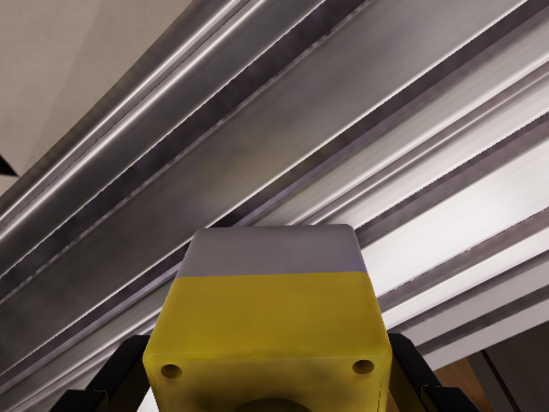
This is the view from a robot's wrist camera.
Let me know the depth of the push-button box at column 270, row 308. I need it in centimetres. Its depth is about 11.3cm.
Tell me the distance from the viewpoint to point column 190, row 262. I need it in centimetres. 13.8cm, roughly.
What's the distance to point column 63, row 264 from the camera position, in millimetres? Roughly 173mm.
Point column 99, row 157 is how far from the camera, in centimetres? I'd say 14.7cm.
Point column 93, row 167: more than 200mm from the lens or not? no
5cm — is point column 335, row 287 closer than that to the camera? no
